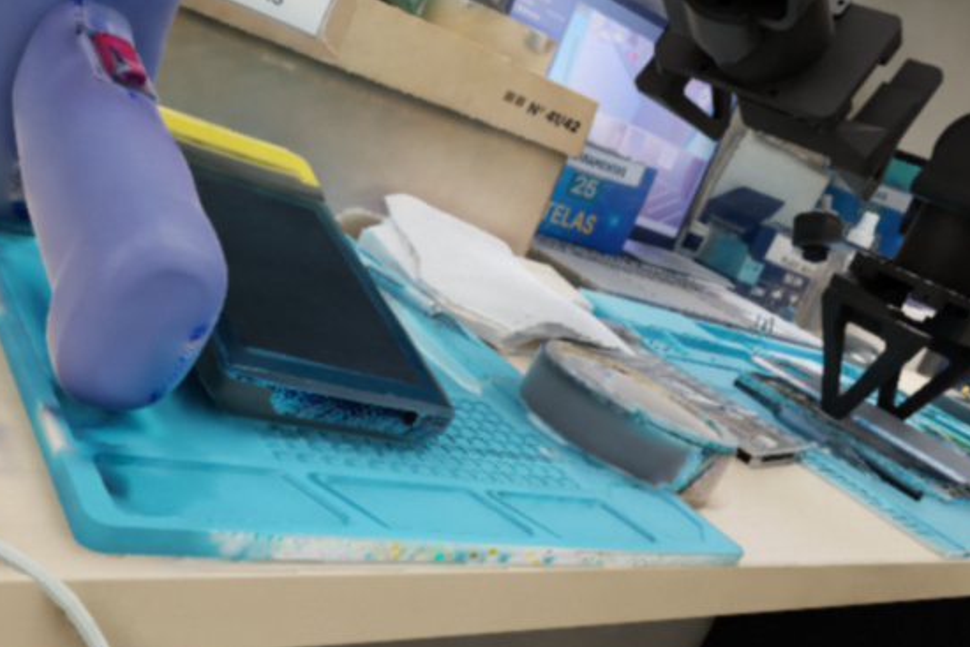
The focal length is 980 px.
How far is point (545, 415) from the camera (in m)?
0.392
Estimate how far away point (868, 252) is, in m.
0.646
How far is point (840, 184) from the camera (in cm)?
124.6
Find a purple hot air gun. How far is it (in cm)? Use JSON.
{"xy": [44, 103], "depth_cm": 29.5}
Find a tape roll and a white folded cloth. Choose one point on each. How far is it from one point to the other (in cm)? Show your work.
Tape roll: pixel (655, 468), depth ~ 37.7 cm
White folded cloth: pixel (404, 244), depth ~ 56.3 cm
Gap across the image ~ 14.4 cm
Depth gap = 56.3 - 37.7 = 18.6 cm
Distance = sqrt(gap across the image**2 + depth gap**2) = sqrt(14.4**2 + 18.6**2) = 23.5 cm
